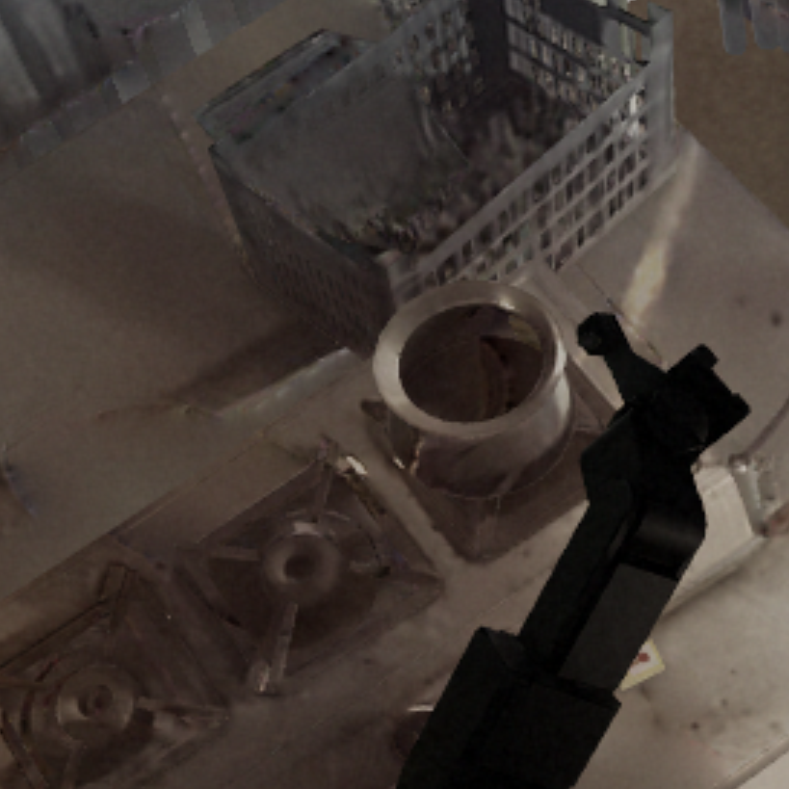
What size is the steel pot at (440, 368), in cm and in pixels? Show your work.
Physical size ≈ 19.8 cm
Edges: (452, 283), (501, 496)
Size in the image = √((501 - 452)² + (496 - 283)²) = 219 px
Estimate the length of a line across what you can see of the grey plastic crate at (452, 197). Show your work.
Physical size ≈ 51.8 cm
Edges: (251, 269), (668, 9)
Size in the image = √((668 - 251)² + (269 - 9)²) = 491 px
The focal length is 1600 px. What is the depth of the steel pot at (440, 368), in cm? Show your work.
Distance = focal length × physical size / size in the image = 1600 × 19.8 / 219 = 144.7 cm
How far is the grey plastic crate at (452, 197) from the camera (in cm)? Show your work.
Distance = focal length × physical size / size in the image = 1600 × 51.8 / 491 = 168.8 cm
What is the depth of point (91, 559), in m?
1.575
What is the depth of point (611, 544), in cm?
114.1
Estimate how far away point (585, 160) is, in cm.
166.9
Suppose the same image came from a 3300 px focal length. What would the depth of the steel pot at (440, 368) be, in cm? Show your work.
Distance = focal length × physical size / size in the image = 3300 × 19.8 / 219 = 298.4 cm
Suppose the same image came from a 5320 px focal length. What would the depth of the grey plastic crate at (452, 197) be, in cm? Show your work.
Distance = focal length × physical size / size in the image = 5320 × 51.8 / 491 = 561.3 cm
